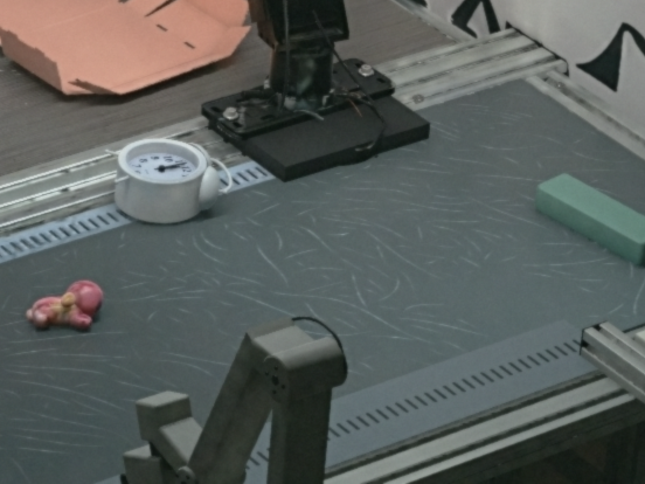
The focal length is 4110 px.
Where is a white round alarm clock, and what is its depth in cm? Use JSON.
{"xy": [172, 182], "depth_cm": 389.9}
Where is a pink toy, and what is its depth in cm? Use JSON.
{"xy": [80, 294], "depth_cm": 374.0}
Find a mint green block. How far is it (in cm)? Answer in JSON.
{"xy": [622, 223], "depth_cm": 394.7}
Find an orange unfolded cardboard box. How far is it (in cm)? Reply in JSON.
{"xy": [48, 15], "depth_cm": 427.9}
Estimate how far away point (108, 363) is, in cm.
369.5
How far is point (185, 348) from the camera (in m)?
3.727
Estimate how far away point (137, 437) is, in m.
3.591
